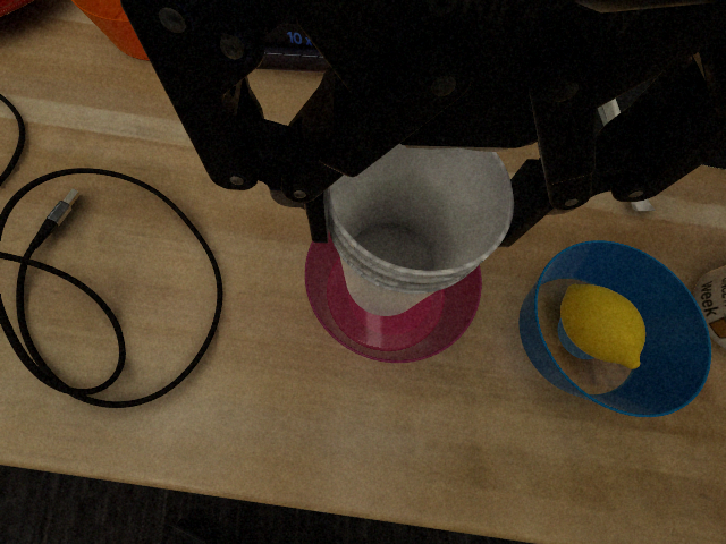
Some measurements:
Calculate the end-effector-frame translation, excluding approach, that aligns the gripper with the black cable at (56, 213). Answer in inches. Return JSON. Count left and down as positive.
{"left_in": 9.9, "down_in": -2.4}
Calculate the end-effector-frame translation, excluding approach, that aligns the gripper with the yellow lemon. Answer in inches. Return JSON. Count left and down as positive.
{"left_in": -5.8, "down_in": 1.3}
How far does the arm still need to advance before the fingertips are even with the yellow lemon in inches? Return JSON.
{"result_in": 2.6}
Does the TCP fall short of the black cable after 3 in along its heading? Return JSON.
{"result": true}
